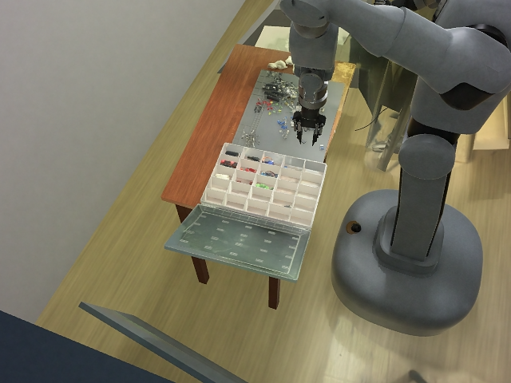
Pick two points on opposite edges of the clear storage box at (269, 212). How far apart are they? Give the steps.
True size ≈ 33.2 cm
Edge pixels: (202, 195), (312, 224)
Apparent size = √((312 - 202)² + (224 - 195)²) = 114 px
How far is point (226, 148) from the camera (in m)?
1.445
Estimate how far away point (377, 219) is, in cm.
184.6
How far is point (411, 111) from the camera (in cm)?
118.7
